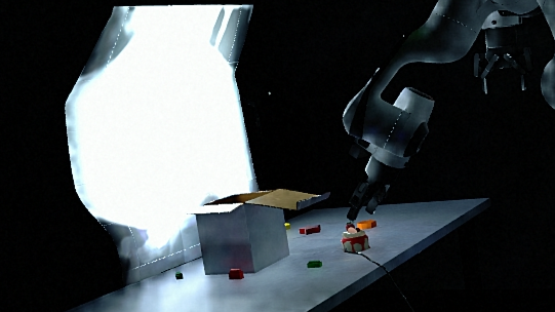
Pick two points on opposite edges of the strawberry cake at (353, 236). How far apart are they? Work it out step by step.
Actual size: about 6.0 cm
Opposite edges: (341, 239), (366, 234)
Size in the image = sqrt((366 - 341)^2 + (239 - 234)^2) = 25 px
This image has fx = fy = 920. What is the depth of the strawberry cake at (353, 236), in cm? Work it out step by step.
Depth = focal length * actual size / size in the image = 920 * 6.0 / 25 = 220.8 cm
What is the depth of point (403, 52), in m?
1.987
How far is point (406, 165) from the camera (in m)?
2.119
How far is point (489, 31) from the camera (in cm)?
229.2
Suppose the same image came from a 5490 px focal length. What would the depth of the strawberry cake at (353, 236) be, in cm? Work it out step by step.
Depth = focal length * actual size / size in the image = 5490 * 6.0 / 25 = 1317.6 cm
